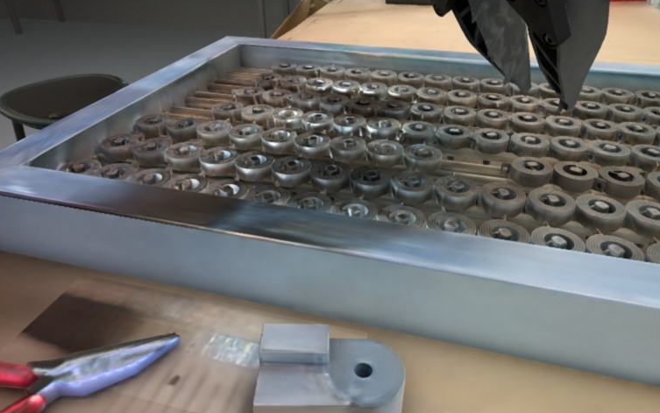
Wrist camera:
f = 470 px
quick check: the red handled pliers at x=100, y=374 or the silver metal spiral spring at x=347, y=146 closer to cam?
red handled pliers
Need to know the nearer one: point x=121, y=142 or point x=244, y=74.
point x=121, y=142
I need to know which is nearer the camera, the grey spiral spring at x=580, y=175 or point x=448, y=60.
grey spiral spring at x=580, y=175
